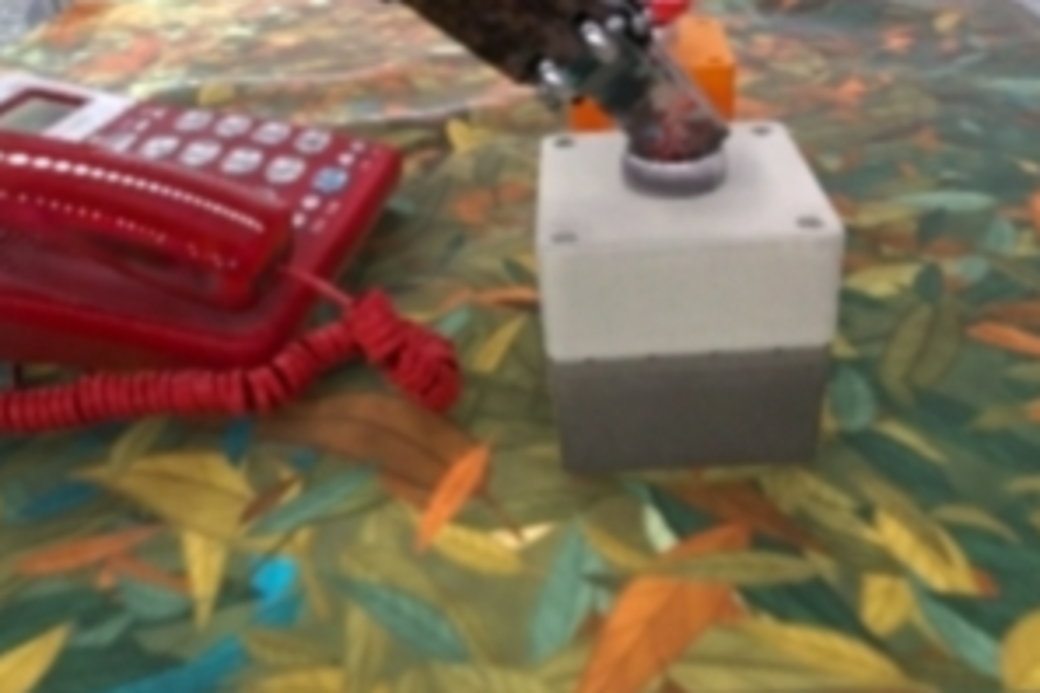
<question>Check whether the white box at pixel (737, 327) measures more than 5 centimetres from side to side. Write 1 for yes and 0 for no.</question>
<answer>1</answer>
<question>For this image, determine the depth of the red coiled phone cord. Report lengths in cm.</question>
<answer>27.5</answer>
<question>How far is the white box at pixel (737, 327) to the red coiled phone cord at pixel (131, 397)? Report lengths in cm.</question>
<answer>19.2</answer>
